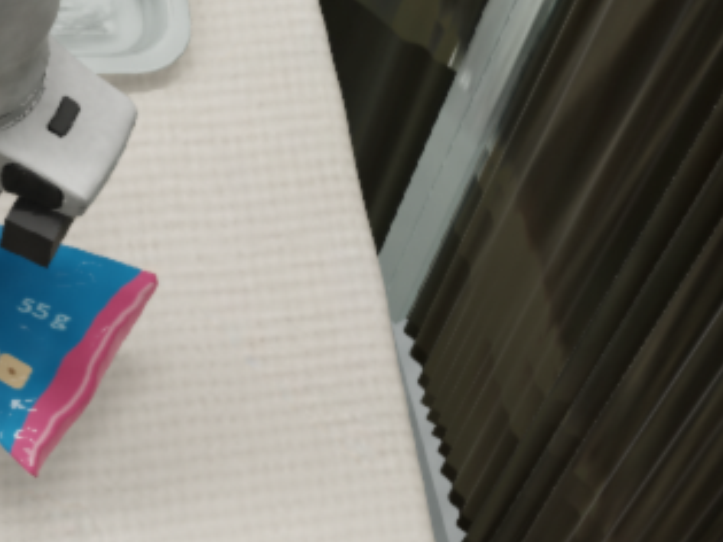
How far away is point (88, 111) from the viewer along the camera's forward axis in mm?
1237

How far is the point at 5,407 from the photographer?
1354 millimetres

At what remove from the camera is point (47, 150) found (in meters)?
1.22

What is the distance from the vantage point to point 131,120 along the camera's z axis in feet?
4.10

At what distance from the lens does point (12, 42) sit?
1.15 m

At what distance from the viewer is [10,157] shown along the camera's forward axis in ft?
3.97

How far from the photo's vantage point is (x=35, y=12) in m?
1.15

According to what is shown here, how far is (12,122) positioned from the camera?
1.21 meters

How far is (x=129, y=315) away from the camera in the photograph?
140.3 cm
